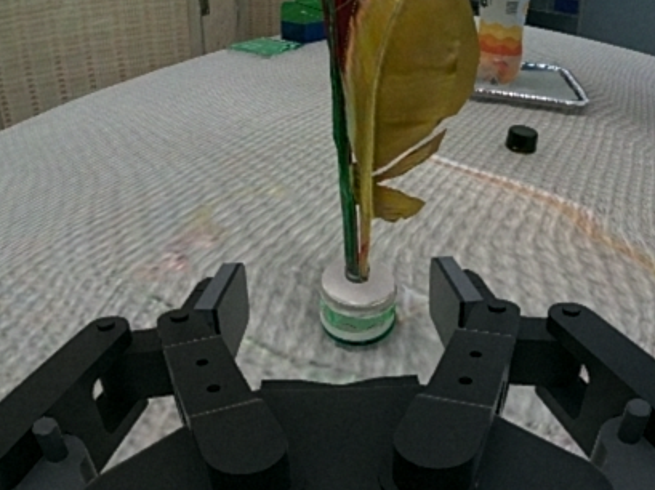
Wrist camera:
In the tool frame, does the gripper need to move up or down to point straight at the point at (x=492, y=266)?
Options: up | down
down

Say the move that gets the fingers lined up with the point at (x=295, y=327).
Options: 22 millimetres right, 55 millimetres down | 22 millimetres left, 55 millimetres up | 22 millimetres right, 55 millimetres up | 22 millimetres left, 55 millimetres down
22 millimetres left, 55 millimetres down

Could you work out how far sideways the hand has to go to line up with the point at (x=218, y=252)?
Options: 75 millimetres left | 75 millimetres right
75 millimetres left

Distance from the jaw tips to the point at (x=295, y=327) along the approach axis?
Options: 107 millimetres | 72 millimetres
72 millimetres

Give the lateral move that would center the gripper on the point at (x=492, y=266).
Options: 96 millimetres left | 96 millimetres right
96 millimetres right

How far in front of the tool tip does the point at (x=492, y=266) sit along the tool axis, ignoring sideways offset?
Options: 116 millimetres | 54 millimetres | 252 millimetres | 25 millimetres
116 millimetres

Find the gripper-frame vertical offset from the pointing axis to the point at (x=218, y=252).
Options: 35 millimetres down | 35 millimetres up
35 millimetres down

